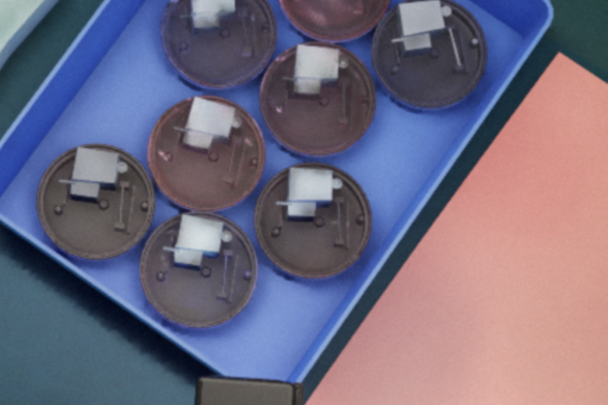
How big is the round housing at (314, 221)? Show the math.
Actual span ~ 6.5 cm
Edges: (252, 221), (371, 221)
Apparent span = 371 - 252 = 119 px
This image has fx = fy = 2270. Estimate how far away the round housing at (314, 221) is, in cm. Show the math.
Distance from the camera = focal length * actual span / apparent span = 2270 * 6.5 / 119 = 124.0 cm
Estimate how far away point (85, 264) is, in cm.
123.5
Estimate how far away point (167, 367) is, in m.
1.234
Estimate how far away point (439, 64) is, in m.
1.256
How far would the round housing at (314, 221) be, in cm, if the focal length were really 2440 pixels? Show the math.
Distance from the camera = focal length * actual span / apparent span = 2440 * 6.5 / 119 = 133.3 cm
